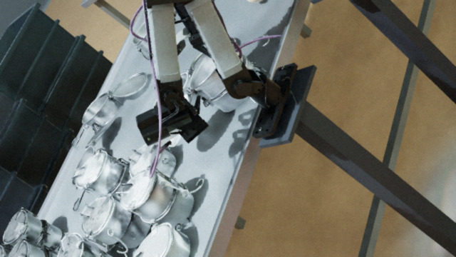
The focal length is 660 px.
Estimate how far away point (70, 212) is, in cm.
226.0
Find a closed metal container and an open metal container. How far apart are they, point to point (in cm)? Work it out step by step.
Closed metal container: at (144, 193), depth ≈ 163.0 cm
Open metal container: at (110, 106), depth ≈ 242.2 cm
Offset across the image ≈ 33.3 cm
Depth offset = 242.2 - 163.0 = 79.2 cm
Total distance = √(offset across the image² + depth offset²) = √(33.3² + 79.2²) = 85.9 cm
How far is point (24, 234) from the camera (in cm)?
213.2
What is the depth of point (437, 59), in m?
1.935
